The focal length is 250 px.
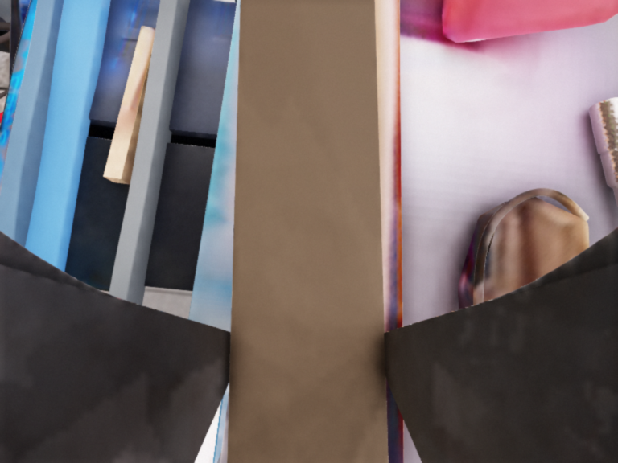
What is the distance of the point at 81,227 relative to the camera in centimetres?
37.1

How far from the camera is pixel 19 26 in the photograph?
399mm

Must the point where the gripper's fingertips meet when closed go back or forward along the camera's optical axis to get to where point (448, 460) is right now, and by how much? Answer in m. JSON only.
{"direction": "back", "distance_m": 0.043}

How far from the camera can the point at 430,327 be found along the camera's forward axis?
5.7cm

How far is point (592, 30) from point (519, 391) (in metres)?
0.217

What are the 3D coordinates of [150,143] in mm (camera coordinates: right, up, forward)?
(-225, 125, 353)

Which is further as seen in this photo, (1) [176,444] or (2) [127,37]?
(2) [127,37]

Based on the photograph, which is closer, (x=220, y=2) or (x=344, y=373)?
(x=344, y=373)

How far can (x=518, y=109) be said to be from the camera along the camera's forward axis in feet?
0.447

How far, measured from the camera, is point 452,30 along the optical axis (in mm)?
129

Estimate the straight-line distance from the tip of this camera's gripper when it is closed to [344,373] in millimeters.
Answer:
17

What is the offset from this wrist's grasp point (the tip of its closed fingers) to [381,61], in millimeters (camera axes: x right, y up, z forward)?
(35, 123, 22)

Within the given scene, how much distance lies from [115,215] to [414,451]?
0.443m

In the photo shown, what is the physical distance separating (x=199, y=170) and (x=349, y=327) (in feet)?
1.207

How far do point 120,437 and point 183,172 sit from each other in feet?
1.304

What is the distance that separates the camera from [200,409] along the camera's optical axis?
65mm

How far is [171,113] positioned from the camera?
0.384 meters

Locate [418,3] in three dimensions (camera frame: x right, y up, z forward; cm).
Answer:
(6.1, 12.8, 13.9)

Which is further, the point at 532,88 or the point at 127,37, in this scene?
the point at 127,37

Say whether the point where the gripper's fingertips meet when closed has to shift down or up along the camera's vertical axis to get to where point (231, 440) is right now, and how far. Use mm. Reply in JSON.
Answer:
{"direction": "down", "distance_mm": 25}

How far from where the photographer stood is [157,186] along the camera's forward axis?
0.370 m

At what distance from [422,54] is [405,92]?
24mm

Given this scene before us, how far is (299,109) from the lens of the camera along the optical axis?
9.5cm

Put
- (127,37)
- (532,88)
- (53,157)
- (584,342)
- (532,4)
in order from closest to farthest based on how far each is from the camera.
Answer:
(584,342)
(532,4)
(532,88)
(53,157)
(127,37)

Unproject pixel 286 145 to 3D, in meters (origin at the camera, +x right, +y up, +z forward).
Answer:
(-0.009, 0.032, 0.093)

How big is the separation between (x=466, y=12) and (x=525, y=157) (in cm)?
8.0

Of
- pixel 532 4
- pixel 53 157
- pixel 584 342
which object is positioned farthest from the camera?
pixel 53 157
